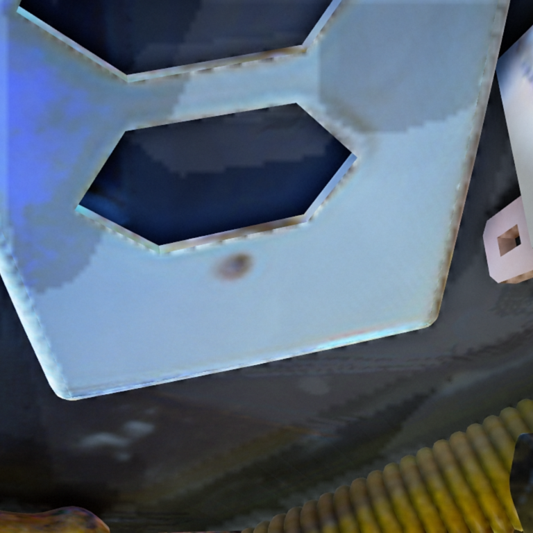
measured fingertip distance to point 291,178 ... 4.3 centimetres.
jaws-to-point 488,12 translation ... 3.2 centimetres right, then 6.0 centimetres up, then 1.1 centimetres forward.
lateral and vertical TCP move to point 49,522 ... 4.5 centimetres left, then 4.9 centimetres down.
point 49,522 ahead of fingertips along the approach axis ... 3.7 centimetres.
